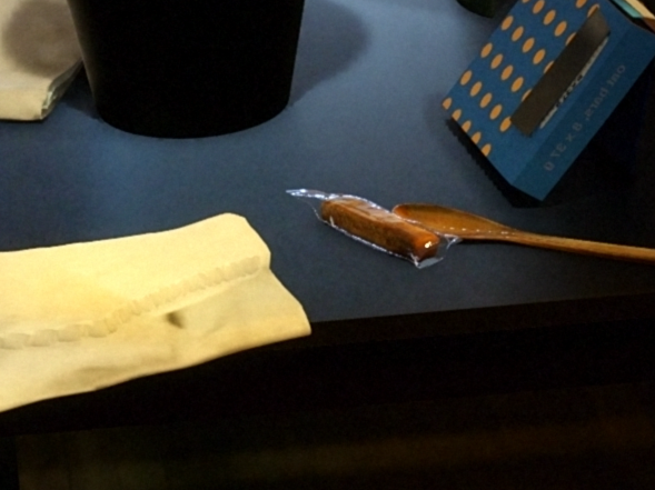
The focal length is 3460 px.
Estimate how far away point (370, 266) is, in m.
2.668
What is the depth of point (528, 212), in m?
2.737
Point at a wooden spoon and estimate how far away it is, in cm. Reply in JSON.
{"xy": [478, 230], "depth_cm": 269.9}
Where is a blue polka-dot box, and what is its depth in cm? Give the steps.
Position in the image: (567, 55)
Opposite edges: (505, 178), (640, 2)
Apparent size = √((640 − 505)² + (178 − 2)²) = 222 px
Physical size ≈ 17.3 cm
Depth = focal length × physical size / apparent size = 3460 × 17.3 / 222 = 269.6 cm
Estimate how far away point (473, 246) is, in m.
2.687
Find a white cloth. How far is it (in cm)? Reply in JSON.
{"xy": [56, 335], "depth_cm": 255.6}
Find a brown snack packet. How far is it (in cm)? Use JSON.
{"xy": [340, 213], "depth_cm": 271.6}
